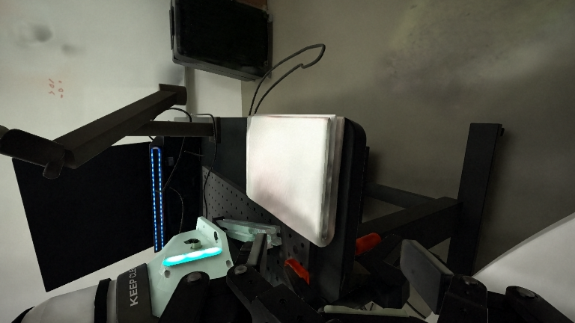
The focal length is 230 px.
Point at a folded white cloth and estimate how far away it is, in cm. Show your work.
Position in the image: (299, 177)
Edges: (290, 227), (296, 114)
Size in pixels = √((296 − 290)² + (227 − 114)²) = 113 px
Actual size ≈ 12.7 cm
Distance = focal length × actual size ÷ size in pixels = 230 × 12.7 ÷ 113 = 25.8 cm
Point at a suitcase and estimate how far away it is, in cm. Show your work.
Position in the image: (210, 35)
Edges: (169, 33), (267, 43)
Size in pixels = √((267 − 169)² + (43 − 33)²) = 99 px
Actual size ≈ 63.6 cm
Distance = focal length × actual size ÷ size in pixels = 230 × 63.6 ÷ 99 = 147.8 cm
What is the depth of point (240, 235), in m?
0.374
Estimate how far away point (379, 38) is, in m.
1.009
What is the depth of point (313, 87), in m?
1.384
